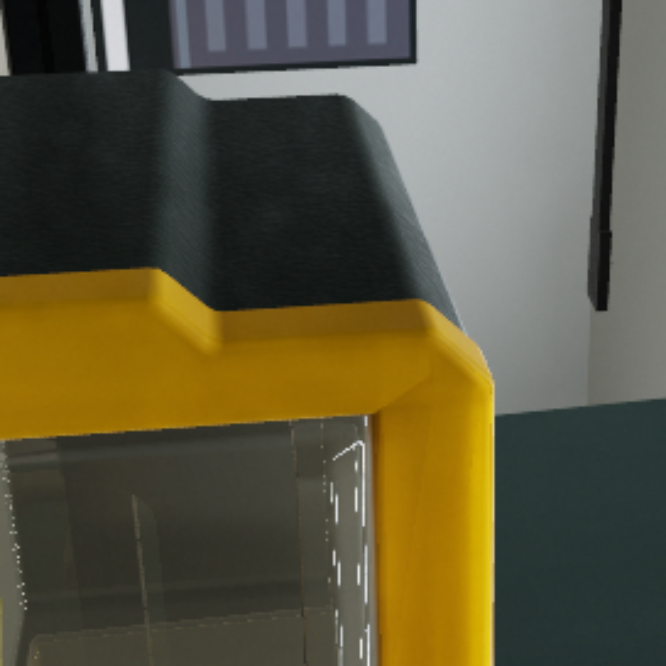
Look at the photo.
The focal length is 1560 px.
1. What's the range from the camera to point 89,317, in mm? Leave out the unit.
234
2. How far from the camera would you say point 250,260 is, in mm? Leave out the unit.
274
3. Depth of point 82,91 from the viewer, in mm? Leave out the unit.
352
4. Next, the distance between point 390,557 and point 378,623. Measure in mm. Leave out the unit.
14
5. What's the z-distance of point 378,623 from the camera, in mm? Leave out the unit.
264
6. Along the viewing direction, how far away is point 432,260, in mm? Leave out the unit.
290
7. Point 326,270 — depth, in mm? Leave out the unit.
268
